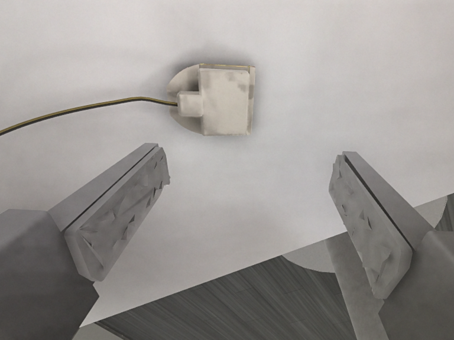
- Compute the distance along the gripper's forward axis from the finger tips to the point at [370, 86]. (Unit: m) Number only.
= 0.053
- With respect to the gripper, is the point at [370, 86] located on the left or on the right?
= right
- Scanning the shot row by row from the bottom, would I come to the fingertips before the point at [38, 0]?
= yes
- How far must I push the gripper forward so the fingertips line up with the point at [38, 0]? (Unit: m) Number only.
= 0.054
